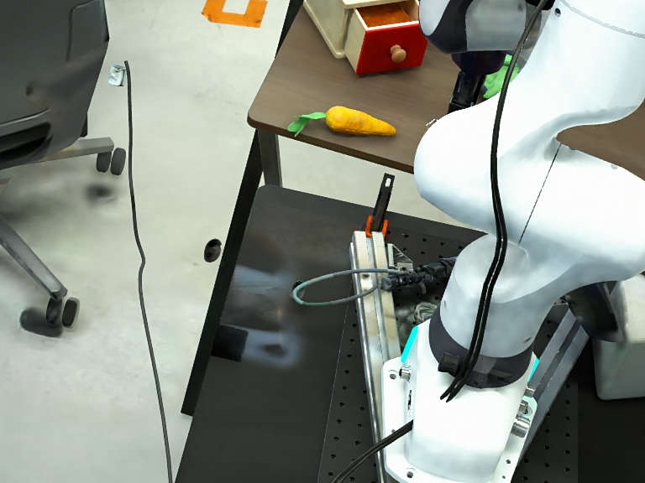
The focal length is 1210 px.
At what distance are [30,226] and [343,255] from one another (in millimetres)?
1108

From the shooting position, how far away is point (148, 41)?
3.004 meters

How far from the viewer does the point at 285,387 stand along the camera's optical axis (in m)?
1.486

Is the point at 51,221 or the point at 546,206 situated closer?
the point at 546,206

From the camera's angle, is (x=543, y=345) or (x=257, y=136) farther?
(x=257, y=136)

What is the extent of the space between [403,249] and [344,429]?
31.5 cm

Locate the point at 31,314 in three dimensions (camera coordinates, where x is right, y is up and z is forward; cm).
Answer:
(-57.6, -14.5, 239.5)

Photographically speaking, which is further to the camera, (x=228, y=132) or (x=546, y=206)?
(x=228, y=132)

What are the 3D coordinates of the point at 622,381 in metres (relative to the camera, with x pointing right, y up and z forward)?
(0.376, -0.176, 1.514)

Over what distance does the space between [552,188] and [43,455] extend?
1346 mm

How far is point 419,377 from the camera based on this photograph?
52.87 inches

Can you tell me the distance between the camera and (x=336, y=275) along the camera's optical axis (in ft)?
4.987

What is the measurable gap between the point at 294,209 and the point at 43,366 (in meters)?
0.848

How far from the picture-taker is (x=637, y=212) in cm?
113.5

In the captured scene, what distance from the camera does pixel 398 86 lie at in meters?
1.917

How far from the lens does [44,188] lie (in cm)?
262.6

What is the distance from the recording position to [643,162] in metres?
1.874
